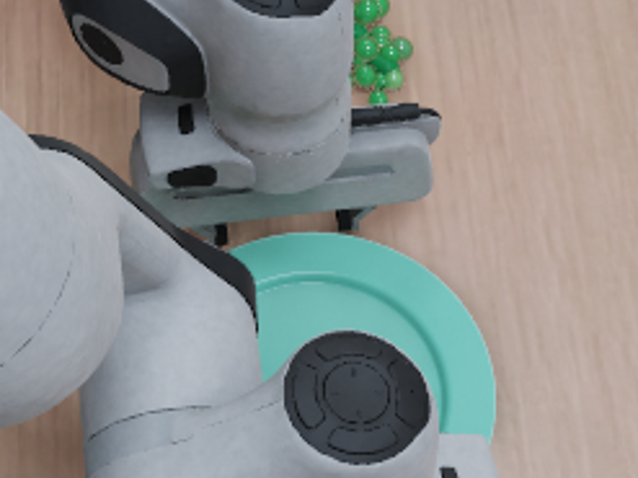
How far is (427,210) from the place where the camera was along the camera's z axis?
1143 mm

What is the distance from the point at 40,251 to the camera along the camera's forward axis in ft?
1.796

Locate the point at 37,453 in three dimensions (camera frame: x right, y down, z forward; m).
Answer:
(-0.187, 0.142, 1.051)

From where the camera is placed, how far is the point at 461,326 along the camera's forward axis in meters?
1.084

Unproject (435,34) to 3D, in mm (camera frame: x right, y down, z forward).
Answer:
(87, -153, 1216)

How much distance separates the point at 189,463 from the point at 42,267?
23.0 cm

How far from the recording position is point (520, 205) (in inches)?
45.09

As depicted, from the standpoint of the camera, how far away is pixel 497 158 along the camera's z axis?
1.164 metres

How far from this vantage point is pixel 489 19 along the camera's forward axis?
122.3cm

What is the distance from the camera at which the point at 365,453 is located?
29.07 inches

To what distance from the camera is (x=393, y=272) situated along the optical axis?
1.104m

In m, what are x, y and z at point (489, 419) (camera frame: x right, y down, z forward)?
(0.112, 0.119, 1.051)

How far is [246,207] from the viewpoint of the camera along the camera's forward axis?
1.060 meters
